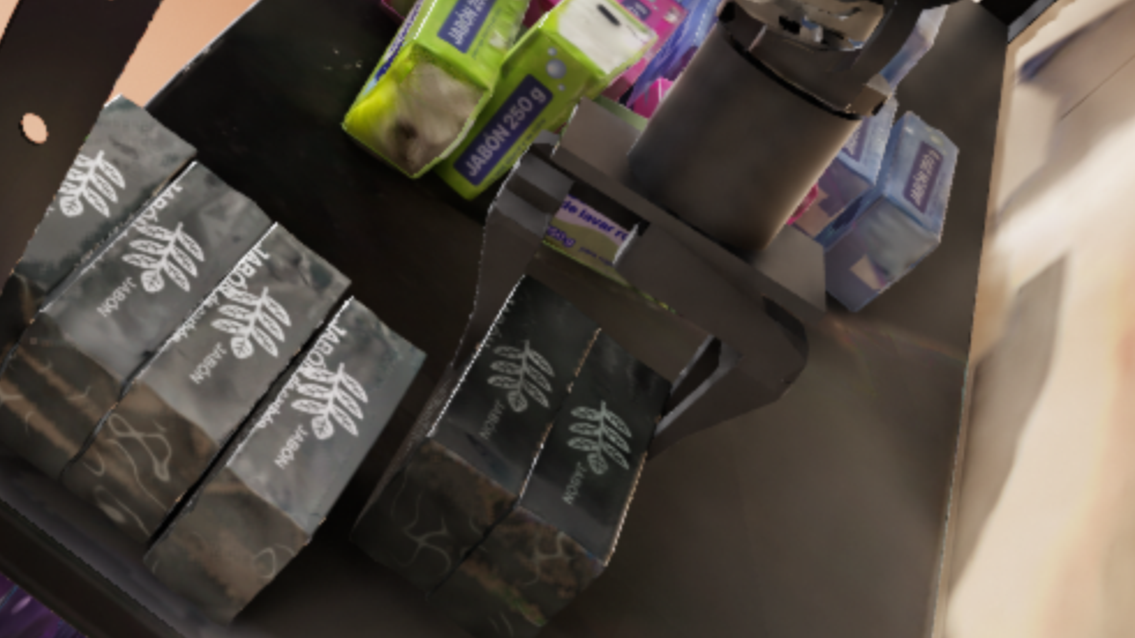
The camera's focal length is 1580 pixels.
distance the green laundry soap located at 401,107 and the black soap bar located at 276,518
10.3 in
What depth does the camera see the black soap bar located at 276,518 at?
18.8 in
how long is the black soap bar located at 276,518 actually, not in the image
4.5 in
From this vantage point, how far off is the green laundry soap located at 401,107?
27.3 in
